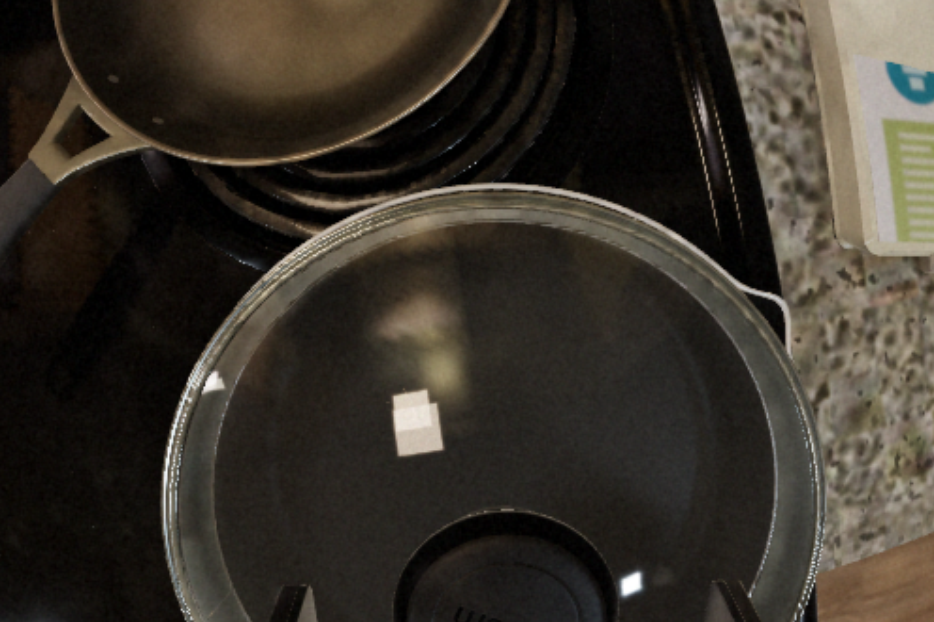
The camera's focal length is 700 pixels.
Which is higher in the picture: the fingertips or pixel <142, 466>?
pixel <142, 466>
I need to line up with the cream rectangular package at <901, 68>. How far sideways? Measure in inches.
right: 7.9 in
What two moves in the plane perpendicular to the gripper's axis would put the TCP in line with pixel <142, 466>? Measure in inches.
left: 6.7 in, then down: 2.1 in
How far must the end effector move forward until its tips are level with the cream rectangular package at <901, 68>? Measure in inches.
about 7.0 in
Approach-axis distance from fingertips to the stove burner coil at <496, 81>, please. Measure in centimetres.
about 17.1 cm
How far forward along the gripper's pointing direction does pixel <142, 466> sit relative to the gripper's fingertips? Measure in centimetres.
about 14.0 cm
